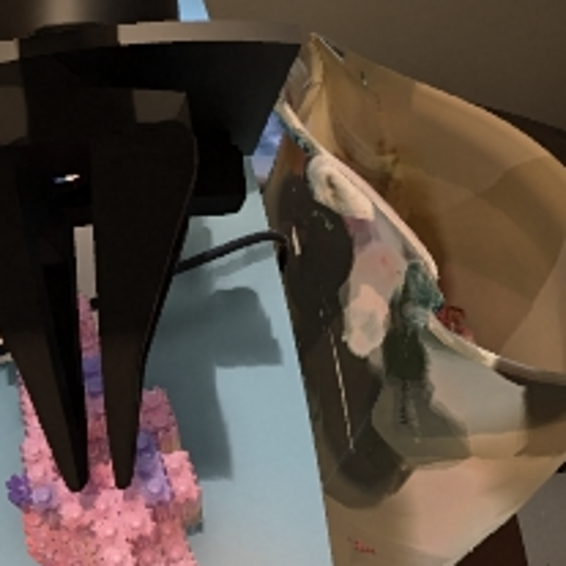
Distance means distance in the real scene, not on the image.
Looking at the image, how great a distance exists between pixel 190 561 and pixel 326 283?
16.7 centimetres

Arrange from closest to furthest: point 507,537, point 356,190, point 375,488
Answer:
point 356,190, point 375,488, point 507,537

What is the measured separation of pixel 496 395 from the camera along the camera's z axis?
195mm

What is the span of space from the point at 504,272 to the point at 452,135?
0.414 ft

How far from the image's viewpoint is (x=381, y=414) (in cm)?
21.7

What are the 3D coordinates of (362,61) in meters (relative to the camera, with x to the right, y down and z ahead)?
(0.071, -0.189, 0.397)

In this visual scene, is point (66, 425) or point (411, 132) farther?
point (411, 132)

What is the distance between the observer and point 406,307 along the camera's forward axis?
180 millimetres

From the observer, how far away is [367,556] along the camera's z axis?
12.25 inches

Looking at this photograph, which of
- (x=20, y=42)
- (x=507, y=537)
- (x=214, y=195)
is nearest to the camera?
(x=20, y=42)

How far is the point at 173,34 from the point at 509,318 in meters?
0.40

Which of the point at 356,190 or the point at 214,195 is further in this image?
the point at 356,190

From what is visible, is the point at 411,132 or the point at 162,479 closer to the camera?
the point at 162,479

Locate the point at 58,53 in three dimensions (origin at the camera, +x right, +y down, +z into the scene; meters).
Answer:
(-0.042, -0.051, 0.091)

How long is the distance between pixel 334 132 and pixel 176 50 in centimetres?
37.6

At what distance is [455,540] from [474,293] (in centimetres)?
26.5

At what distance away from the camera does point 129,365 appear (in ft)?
0.32

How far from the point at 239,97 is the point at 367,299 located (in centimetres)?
13.3

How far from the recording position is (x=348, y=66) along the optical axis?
1.299ft

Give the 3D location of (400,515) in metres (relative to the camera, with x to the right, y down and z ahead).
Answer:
(0.072, 0.129, 0.261)

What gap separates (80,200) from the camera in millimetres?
131

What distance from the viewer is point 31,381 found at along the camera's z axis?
0.299ft

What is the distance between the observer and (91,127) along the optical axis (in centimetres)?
9.0
